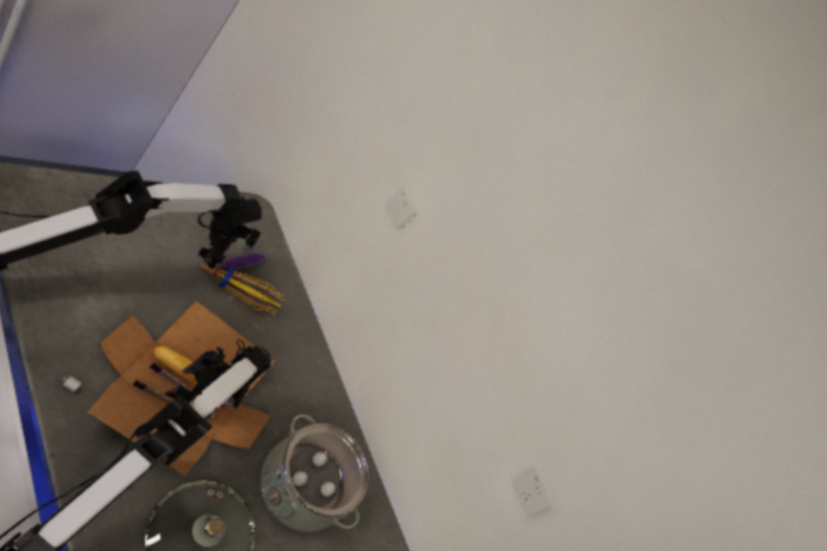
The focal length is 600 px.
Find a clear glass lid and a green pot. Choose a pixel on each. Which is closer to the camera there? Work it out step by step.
Clear glass lid: pixel (179, 543), depth ≈ 127.5 cm
Green pot: pixel (310, 515), depth ≈ 142.5 cm
Depths: 127.5 < 142.5
Closer to the camera: clear glass lid
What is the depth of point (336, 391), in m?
1.820
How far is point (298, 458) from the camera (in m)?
1.520
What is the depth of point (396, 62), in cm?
168.2
